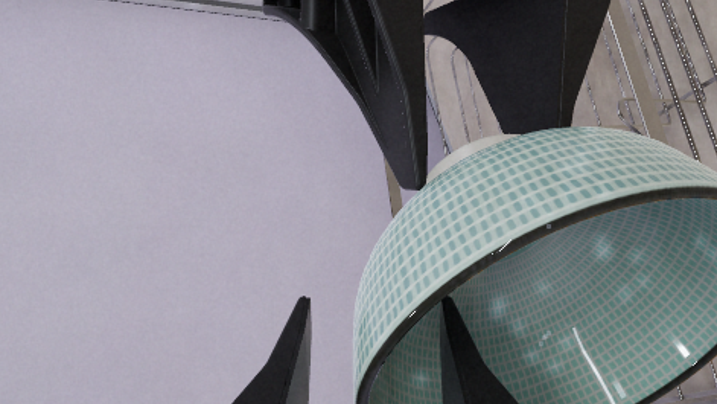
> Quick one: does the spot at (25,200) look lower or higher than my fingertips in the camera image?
The spot at (25,200) is higher in the camera image.
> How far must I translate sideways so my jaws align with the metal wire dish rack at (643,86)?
Looks like 14.0 cm right.
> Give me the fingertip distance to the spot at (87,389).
Looks like 44.3 cm.
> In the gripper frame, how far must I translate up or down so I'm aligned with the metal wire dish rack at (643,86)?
Looks like 0.9 cm up.
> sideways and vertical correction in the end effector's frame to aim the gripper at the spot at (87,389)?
Go 22.5 cm left and 26.1 cm down.
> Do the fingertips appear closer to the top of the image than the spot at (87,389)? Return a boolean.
True.
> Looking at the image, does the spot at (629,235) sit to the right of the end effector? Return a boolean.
True
